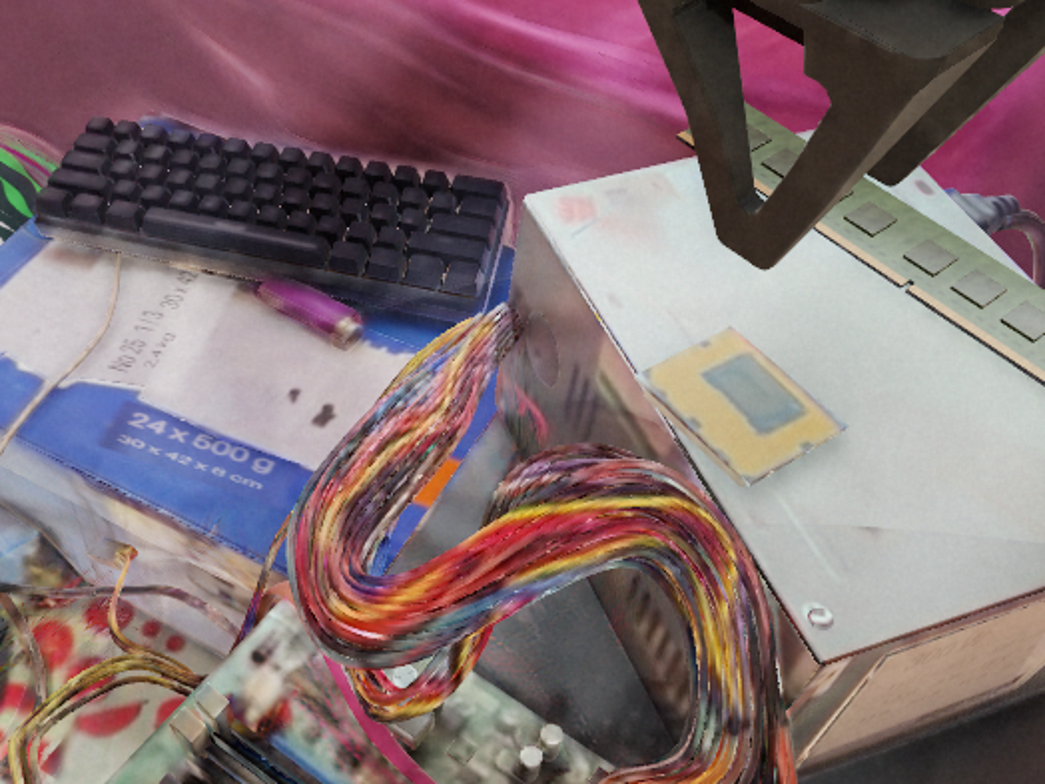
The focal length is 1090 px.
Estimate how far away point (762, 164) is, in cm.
30.0
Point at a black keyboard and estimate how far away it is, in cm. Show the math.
Pixel: (148, 182)
Endpoints: (57, 167), (500, 256)
Size in the image = sqrt((500 - 57)^2 + (256 - 167)^2) = 452 px
True size: about 28.7 cm
Distance = focal length * true size / size in the image = 1090 * 28.7 / 452 = 69.2 cm
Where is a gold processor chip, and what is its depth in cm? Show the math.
Pixel: (722, 421)
Endpoints: (682, 351), (796, 458)
Size in the image = sqrt((796 - 682)^2 + (458 - 351)^2) = 156 px
True size: about 3.7 cm
Distance = focal length * true size / size in the image = 1090 * 3.7 / 156 = 25.9 cm
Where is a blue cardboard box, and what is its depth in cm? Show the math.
Pixel: (108, 429)
Endpoints: (125, 528), (180, 419)
Size in the image = sqrt((180 - 125)^2 + (528 - 419)^2) = 122 px
True size: about 7.3 cm
Distance = focal length * true size / size in the image = 1090 * 7.3 / 122 = 65.2 cm
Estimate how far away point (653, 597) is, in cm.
28.0
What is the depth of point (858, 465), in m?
0.241
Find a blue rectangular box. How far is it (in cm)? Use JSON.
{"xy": [220, 368], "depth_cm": 64.1}
